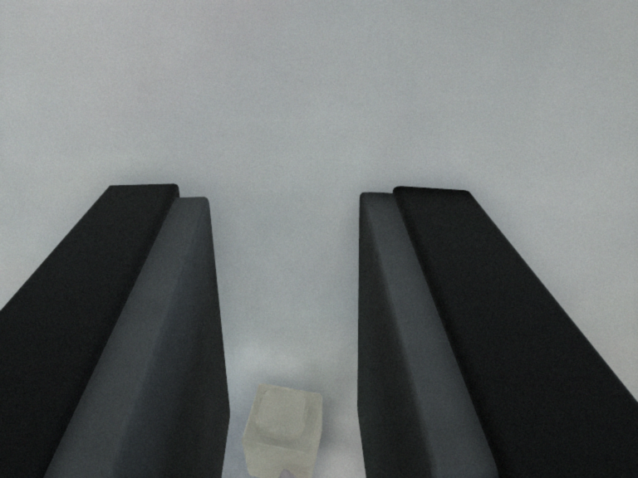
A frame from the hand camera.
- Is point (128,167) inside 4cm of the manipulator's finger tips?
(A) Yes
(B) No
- A
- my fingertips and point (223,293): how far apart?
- 1.2cm
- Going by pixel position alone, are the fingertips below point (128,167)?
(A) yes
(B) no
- A
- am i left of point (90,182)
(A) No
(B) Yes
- A
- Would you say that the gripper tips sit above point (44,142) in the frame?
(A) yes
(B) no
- B
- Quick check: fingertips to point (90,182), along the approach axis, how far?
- 0.7cm
